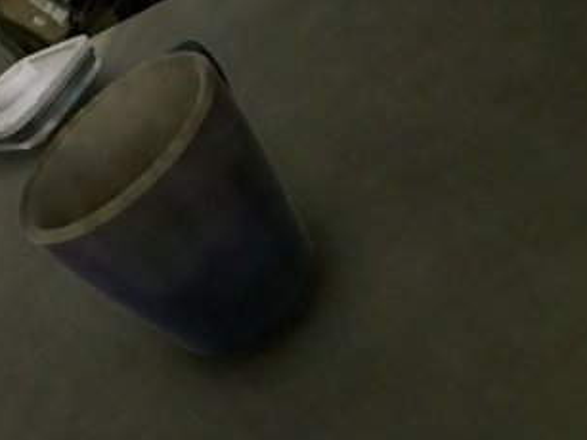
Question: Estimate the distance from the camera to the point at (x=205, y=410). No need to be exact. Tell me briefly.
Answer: 12 cm or so.

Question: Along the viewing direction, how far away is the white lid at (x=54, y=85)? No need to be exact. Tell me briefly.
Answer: 30 cm, roughly.

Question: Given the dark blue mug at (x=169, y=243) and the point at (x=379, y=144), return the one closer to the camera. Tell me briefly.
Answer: Should be the dark blue mug at (x=169, y=243).

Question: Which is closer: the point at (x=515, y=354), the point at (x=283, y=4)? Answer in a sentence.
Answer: The point at (x=515, y=354) sits closer.

